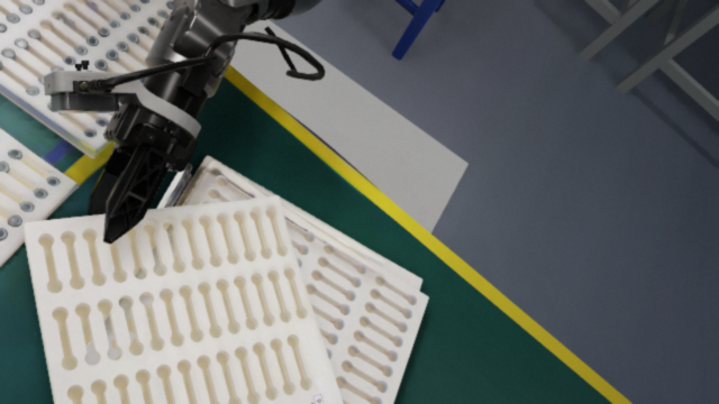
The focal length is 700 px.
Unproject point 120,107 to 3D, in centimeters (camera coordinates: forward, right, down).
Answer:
(54.7, -18.7, -7.4)

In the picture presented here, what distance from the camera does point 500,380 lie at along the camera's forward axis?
2.287 feet

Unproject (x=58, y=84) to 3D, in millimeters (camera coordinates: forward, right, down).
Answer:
(494, -213, -83)

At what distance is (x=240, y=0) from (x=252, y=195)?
0.171 meters

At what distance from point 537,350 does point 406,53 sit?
1.402 metres

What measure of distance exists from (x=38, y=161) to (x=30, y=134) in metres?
0.031

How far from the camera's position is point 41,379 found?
503mm

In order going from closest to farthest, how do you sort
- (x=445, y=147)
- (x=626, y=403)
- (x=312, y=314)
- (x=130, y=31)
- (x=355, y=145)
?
(x=312, y=314), (x=130, y=31), (x=626, y=403), (x=355, y=145), (x=445, y=147)

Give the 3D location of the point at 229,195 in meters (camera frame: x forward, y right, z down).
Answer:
(0.622, -0.116, -0.006)

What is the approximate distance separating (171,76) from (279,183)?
172 mm

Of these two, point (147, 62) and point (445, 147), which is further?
point (445, 147)

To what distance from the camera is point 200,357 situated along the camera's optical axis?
543 millimetres

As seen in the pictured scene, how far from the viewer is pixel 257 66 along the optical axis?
68.39 inches

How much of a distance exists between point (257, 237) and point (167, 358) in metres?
0.132

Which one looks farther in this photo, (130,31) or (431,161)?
(431,161)

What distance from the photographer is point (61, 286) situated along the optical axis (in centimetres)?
51.8

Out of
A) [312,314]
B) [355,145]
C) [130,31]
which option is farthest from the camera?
[355,145]

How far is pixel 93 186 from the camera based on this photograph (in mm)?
589

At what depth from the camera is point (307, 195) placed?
0.689m

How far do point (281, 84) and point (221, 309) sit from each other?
1247 millimetres

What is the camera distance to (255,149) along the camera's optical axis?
26.96 inches

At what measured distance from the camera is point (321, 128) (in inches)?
68.65
